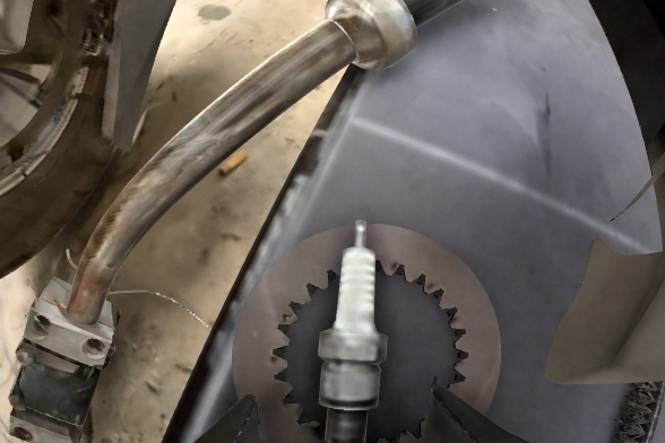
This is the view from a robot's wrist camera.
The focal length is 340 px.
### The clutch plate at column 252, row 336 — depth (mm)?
108 millimetres

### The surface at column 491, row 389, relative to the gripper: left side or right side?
Right

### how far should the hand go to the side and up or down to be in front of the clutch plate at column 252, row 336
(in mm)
Left: 30 millimetres, up: 12 millimetres

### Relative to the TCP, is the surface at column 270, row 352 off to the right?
No

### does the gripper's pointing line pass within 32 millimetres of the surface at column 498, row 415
No

